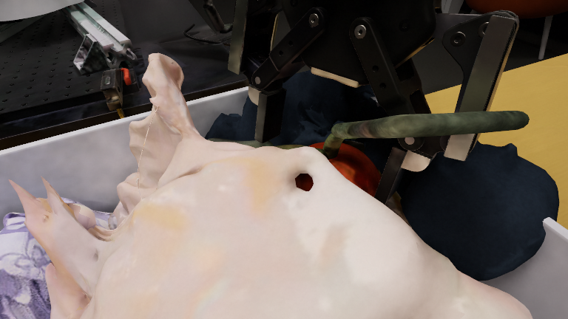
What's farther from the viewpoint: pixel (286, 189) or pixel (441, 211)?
That's pixel (441, 211).
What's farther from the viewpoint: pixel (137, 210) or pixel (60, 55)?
That's pixel (60, 55).
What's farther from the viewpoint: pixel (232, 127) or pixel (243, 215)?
That's pixel (232, 127).
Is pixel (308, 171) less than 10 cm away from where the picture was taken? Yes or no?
no
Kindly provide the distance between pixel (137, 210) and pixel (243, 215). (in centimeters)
They're about 5.1 cm apart.
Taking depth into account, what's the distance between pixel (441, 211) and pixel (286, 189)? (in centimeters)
~9.7 cm
